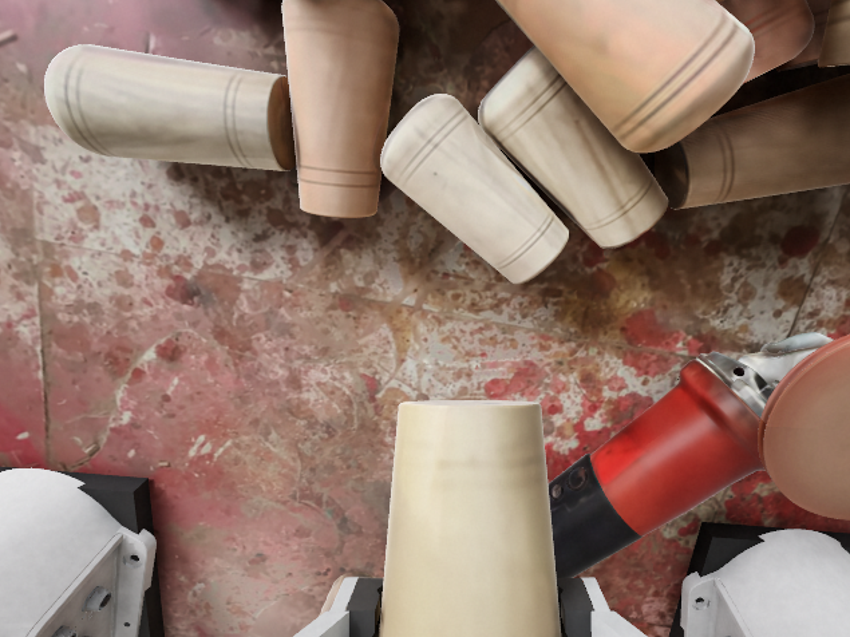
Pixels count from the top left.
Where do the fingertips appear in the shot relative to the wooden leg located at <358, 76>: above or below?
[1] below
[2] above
1
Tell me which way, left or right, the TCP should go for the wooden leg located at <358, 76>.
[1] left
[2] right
1
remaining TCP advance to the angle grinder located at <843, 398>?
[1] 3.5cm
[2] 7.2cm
2
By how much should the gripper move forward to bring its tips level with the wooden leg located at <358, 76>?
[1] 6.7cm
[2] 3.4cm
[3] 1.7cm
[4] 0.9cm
1
